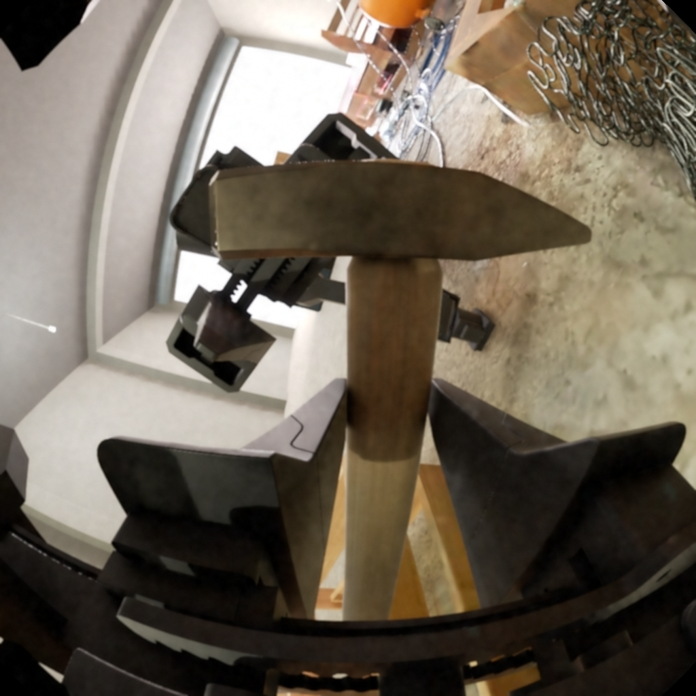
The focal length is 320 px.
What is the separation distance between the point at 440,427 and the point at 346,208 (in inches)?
2.63

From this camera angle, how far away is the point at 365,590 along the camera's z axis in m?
0.14

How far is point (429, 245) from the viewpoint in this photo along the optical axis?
0.07 m

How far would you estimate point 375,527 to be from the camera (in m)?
0.12

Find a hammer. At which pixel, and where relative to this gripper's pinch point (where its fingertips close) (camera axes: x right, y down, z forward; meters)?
(383,328), offset (-0.002, -0.021, -0.024)

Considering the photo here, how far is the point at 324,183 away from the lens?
0.07 meters

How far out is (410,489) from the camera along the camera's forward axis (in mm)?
109

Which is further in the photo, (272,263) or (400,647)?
(272,263)

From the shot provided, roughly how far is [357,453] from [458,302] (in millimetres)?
484

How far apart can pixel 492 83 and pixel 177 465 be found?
697 millimetres

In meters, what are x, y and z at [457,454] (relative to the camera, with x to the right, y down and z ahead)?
(0.029, 0.029, 0.080)

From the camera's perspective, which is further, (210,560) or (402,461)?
(402,461)

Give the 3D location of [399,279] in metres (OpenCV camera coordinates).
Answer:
(0.013, -0.017, 0.080)

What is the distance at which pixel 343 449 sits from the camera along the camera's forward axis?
0.309 ft

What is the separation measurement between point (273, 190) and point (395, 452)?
84 millimetres

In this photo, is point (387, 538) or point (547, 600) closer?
point (547, 600)

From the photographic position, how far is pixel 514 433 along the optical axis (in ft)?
0.20

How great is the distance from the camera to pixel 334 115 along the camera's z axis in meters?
0.15
